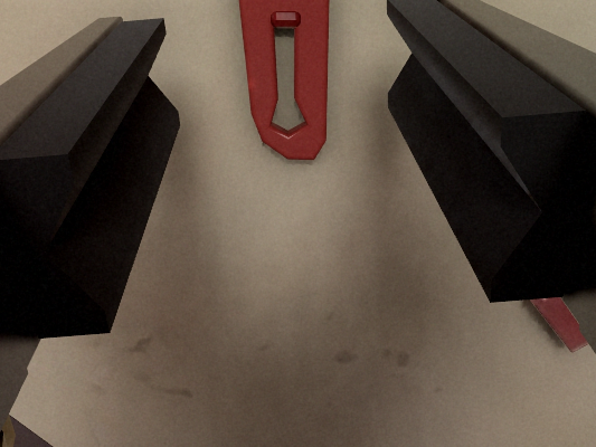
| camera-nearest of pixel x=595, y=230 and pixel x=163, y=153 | pixel x=595, y=230 |
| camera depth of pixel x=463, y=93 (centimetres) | 7.6 |
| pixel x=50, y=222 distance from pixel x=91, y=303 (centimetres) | 1.0 |
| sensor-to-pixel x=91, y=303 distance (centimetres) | 7.0 |
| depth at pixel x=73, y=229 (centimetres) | 7.4 |
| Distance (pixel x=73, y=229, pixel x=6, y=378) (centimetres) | 1.8 |
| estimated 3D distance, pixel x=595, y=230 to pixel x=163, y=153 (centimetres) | 7.0 |
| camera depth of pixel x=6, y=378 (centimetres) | 6.3 |
